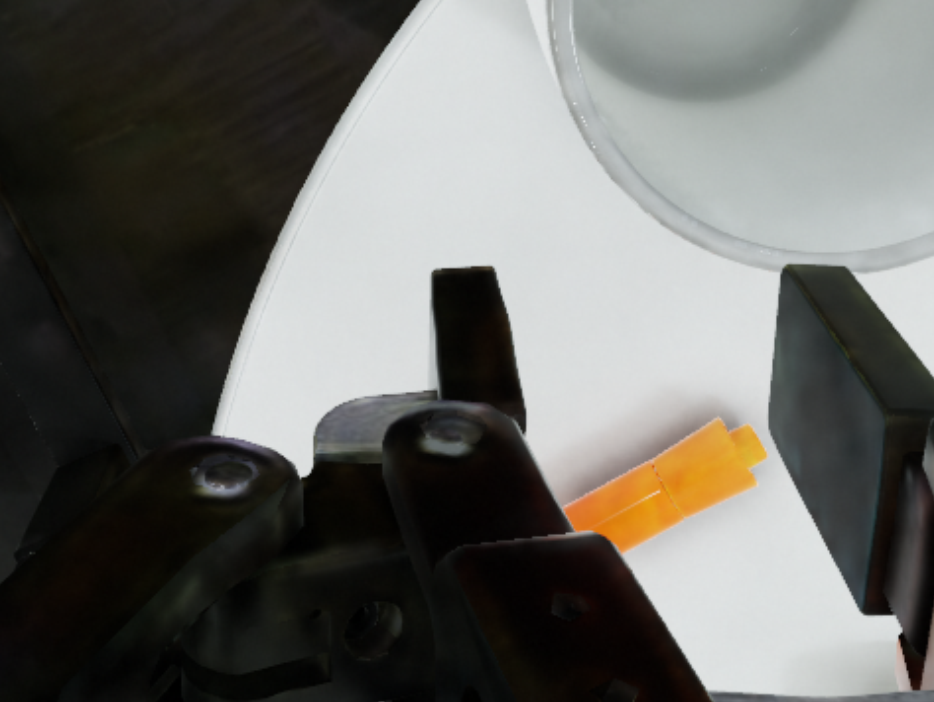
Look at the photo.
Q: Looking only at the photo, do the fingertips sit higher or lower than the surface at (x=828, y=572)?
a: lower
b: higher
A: b
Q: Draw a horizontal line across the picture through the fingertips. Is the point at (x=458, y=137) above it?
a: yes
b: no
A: a
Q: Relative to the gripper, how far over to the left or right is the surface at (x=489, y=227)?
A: 0.1 centimetres left
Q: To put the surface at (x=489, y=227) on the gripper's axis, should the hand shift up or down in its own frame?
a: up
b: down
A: b
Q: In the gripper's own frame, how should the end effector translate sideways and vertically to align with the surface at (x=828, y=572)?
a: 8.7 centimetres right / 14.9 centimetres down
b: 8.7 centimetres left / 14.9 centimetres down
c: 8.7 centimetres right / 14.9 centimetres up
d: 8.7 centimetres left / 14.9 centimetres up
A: a
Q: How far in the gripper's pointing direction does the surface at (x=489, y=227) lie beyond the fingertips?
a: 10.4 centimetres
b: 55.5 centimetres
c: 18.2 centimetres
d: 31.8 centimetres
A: c
